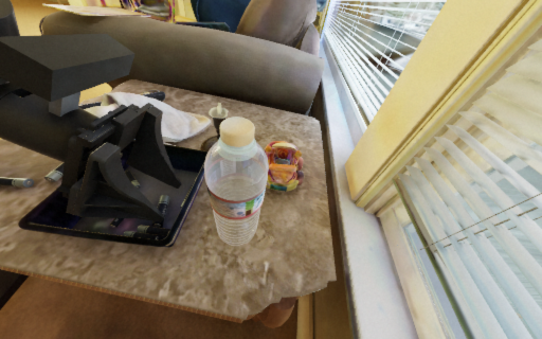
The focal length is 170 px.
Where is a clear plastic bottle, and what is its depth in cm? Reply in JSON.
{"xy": [237, 203], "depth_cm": 16.3}
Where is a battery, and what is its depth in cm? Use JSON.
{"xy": [6, 181], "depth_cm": 26.1}
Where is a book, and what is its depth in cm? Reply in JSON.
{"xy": [91, 13], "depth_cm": 49.0}
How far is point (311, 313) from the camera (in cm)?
55.2
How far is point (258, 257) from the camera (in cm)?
25.2
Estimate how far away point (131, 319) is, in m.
0.590
